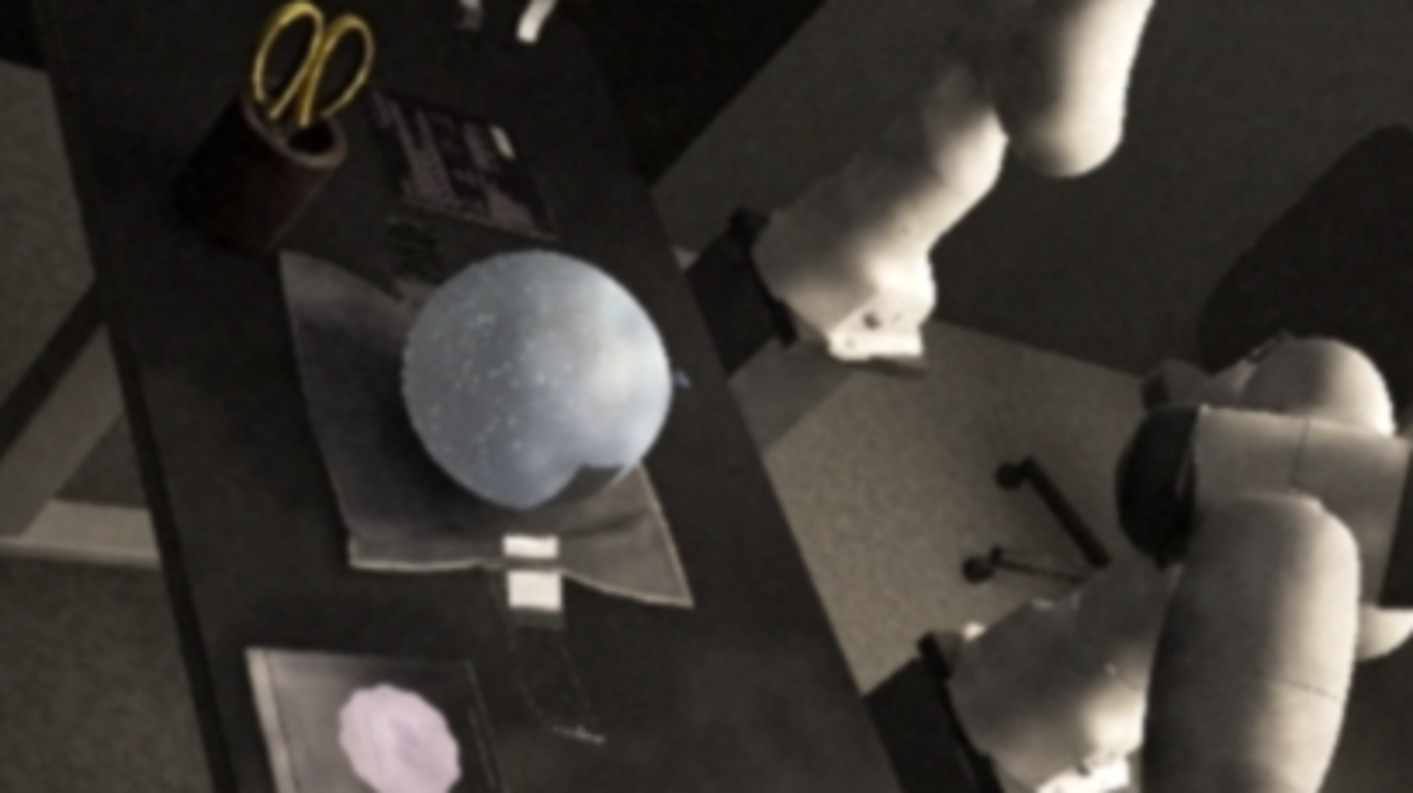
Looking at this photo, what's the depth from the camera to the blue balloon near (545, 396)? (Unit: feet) 4.2 feet, roughly.
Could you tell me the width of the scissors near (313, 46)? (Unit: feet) 0.3 feet, roughly.
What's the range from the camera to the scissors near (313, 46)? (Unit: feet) It's about 4.3 feet away.
